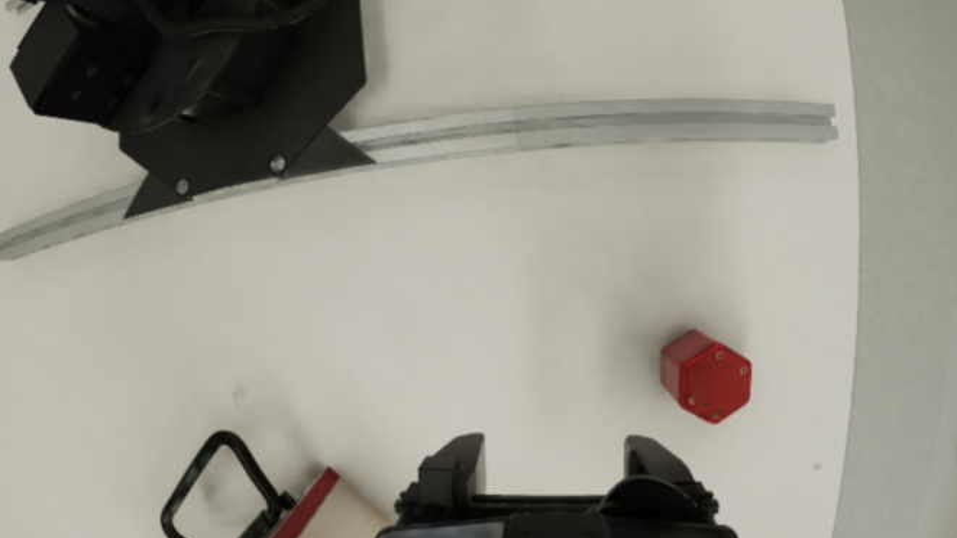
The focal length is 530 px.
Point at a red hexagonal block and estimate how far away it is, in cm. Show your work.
Location: (710, 365)
Edges: (684, 408), (724, 344)
Apparent span = √((724 - 684)² + (408 - 344)²) = 75 px
True span ≈ 3.8 cm
Depth = focal length · true span / apparent span = 530 · 3.8 / 75 = 26.9 cm
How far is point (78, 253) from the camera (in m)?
0.26
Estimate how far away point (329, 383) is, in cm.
28.7
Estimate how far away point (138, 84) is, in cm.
16.3
